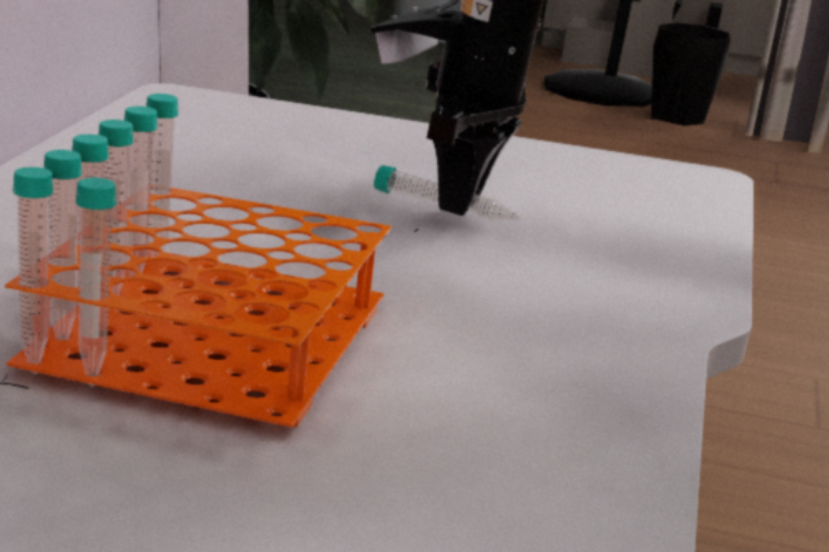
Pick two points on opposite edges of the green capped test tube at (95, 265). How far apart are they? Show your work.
Actual size ≈ 5.1 cm
Edges: (95, 210), (95, 300)
Size in the image = 300 − 210 = 90 px
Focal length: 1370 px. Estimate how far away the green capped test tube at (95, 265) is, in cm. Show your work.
Depth = focal length × actual size ÷ size in the image = 1370 × 5.1 ÷ 90 = 77.6 cm
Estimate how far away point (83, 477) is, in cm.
68.1
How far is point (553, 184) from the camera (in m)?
1.18
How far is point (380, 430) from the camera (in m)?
0.75
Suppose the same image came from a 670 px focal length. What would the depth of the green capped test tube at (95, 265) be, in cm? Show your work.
Depth = focal length × actual size ÷ size in the image = 670 × 5.1 ÷ 90 = 38.0 cm
